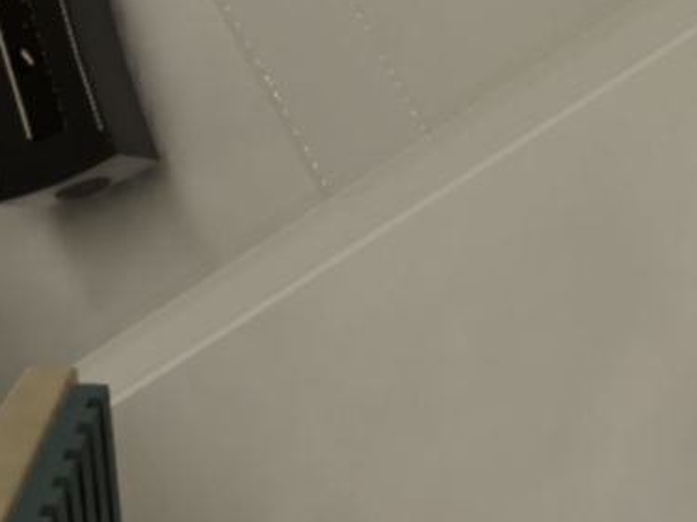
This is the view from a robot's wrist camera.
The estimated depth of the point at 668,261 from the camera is 26.5 cm.
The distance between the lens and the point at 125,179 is 29.1 cm.
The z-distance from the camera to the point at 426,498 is 27.7 cm.
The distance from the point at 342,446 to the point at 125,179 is 4.9 cm.
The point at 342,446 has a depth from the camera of 28.2 cm.
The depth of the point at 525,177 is 27.3 cm.
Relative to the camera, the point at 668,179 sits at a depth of 26.6 cm.
